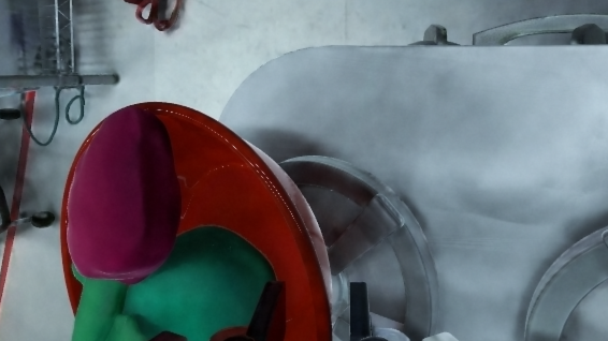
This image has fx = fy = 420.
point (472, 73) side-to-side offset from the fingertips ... 67mm right
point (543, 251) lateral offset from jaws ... 95mm right
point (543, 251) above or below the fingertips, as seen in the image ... above
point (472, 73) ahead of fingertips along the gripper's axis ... 32mm
